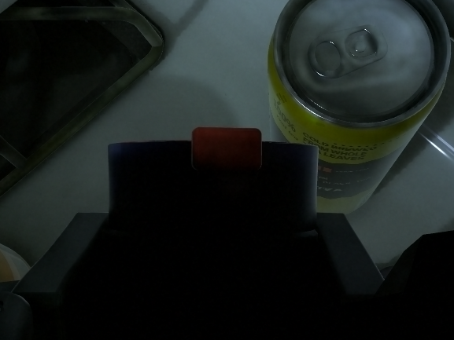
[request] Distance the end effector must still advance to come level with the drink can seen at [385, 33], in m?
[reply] Approximately 0.08 m.
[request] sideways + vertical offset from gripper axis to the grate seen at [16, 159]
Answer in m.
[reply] It's 0.11 m to the left and 0.03 m down.
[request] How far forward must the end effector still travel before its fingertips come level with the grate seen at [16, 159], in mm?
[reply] Around 194 mm forward.
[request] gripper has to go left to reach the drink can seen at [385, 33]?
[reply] No
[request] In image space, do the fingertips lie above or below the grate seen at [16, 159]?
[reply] In the photo, the fingertips are below the grate seen at [16, 159].
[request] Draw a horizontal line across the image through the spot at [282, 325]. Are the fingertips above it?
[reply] Yes.
